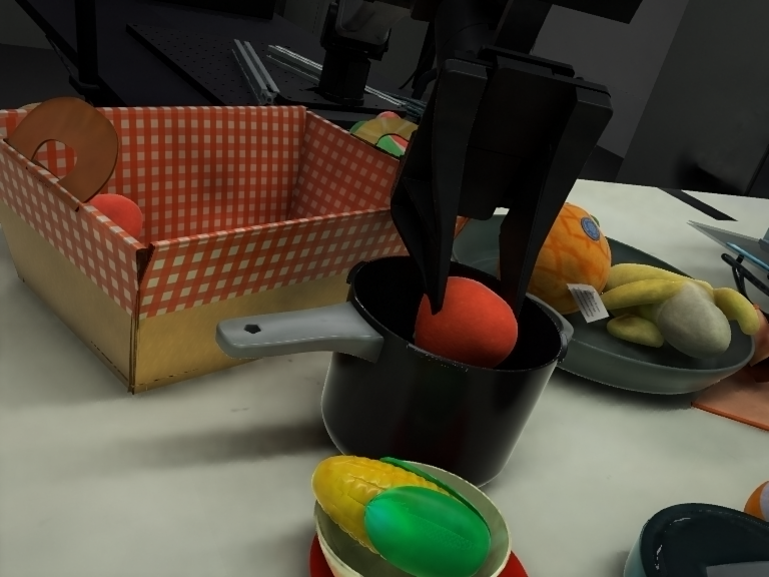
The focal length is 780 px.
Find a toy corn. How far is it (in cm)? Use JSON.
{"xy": [392, 509], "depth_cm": 29.8}
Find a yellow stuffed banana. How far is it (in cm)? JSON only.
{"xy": [640, 297], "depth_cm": 58.6}
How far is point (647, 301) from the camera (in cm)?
58.6
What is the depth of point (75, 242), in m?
0.38
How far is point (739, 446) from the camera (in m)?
0.52
